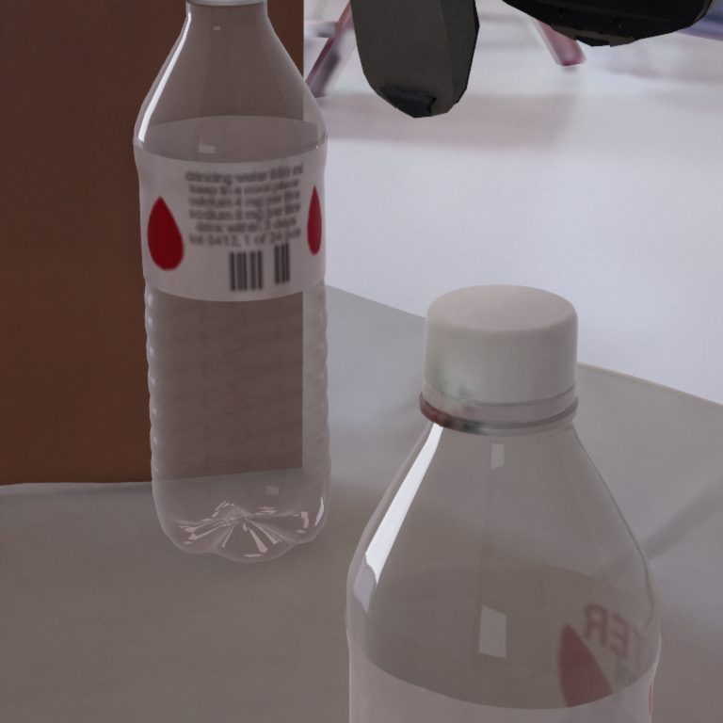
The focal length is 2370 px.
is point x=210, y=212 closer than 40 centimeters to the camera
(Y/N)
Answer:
N
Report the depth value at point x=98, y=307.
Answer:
about 92.4 centimeters
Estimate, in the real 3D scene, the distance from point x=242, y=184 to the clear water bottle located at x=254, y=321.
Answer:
about 5.2 centimeters
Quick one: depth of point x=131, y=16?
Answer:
about 88.4 centimeters
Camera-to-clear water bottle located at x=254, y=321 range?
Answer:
about 84.4 centimeters
